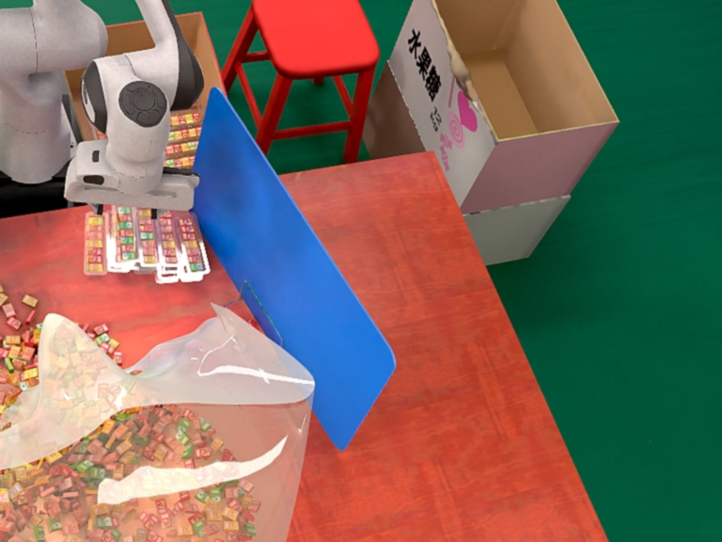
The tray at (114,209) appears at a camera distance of 2.20 m.
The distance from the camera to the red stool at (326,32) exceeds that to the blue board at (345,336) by 1.08 m.
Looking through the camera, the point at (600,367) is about 3.19 m away.
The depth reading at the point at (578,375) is 3.16 m.
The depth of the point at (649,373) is 3.22 m.
